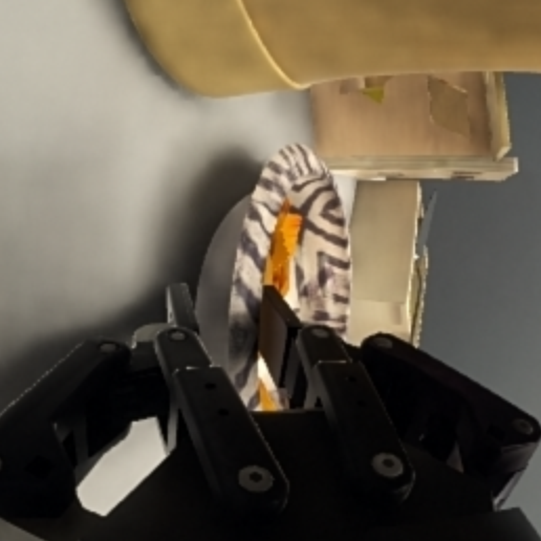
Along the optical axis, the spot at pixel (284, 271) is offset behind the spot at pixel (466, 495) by 17.7 cm.
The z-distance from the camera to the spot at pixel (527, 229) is 142.6 cm.
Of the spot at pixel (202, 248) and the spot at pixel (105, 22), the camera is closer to the spot at pixel (105, 22).
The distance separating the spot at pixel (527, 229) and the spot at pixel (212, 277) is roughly 155.2 cm.
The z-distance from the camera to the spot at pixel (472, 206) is 151.0 cm.
